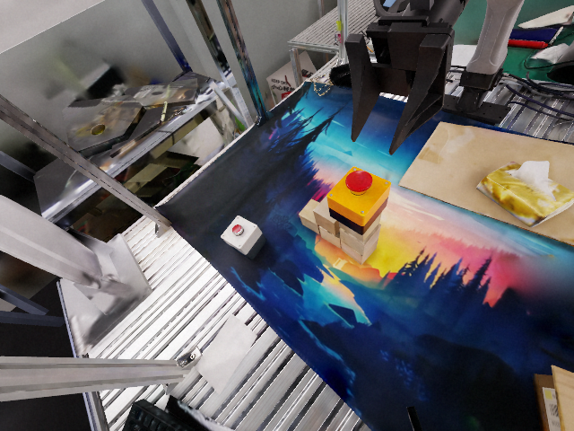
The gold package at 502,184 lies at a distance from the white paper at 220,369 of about 0.739 m.
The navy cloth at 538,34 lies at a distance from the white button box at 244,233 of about 1.347 m.
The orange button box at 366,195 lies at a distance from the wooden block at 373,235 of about 0.133 m.
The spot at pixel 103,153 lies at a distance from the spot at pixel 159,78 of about 0.921 m.
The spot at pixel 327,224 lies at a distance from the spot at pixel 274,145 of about 0.467 m.
